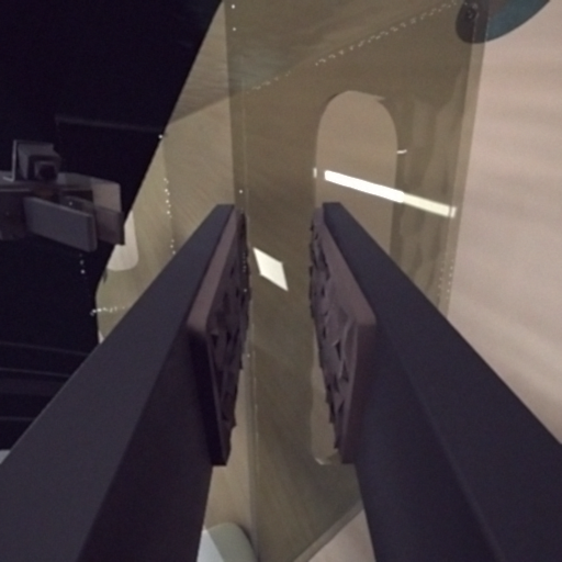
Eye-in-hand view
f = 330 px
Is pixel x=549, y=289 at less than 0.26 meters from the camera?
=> yes
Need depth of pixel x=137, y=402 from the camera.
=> 0.024 meters
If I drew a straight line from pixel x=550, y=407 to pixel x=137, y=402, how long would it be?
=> 0.139 meters
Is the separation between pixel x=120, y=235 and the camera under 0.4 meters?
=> yes
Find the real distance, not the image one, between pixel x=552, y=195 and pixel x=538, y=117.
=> 0.038 meters
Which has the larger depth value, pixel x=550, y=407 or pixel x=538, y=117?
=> pixel x=538, y=117
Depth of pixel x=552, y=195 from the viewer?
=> 0.127 meters
